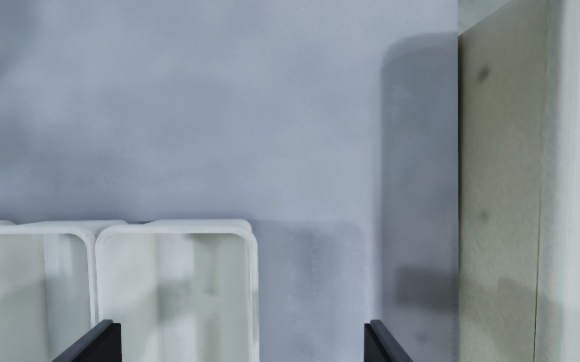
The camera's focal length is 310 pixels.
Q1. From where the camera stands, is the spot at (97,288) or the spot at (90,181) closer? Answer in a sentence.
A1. That's the spot at (97,288).

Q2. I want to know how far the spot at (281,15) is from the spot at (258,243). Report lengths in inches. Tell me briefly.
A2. Just about 6.7in.

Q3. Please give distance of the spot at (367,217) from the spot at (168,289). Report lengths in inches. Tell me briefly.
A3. ~6.4in

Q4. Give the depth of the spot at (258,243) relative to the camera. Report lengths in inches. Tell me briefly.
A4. Roughly 9.4in from the viewpoint.

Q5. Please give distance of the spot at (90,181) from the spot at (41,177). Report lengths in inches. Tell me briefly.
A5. Estimated: 1.5in.

